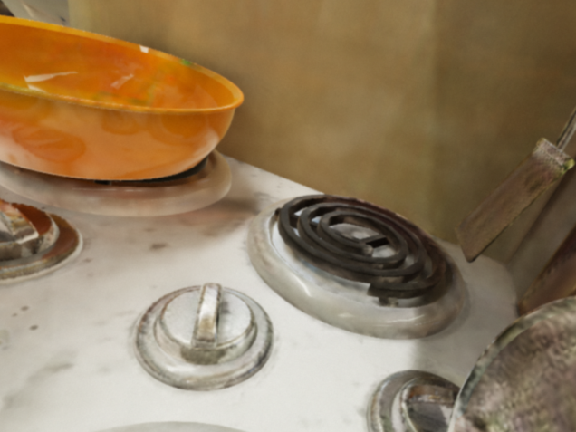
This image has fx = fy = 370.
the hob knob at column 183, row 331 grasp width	4 cm
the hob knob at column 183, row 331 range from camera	13 cm
